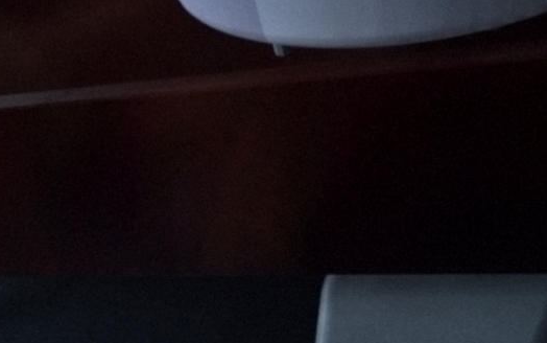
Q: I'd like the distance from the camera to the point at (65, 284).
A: 39.2 in.
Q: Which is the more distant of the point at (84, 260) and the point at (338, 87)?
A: The point at (84, 260).
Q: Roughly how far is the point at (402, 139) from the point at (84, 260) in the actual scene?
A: 14.7 in.
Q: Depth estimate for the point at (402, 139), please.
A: 12.6 in.
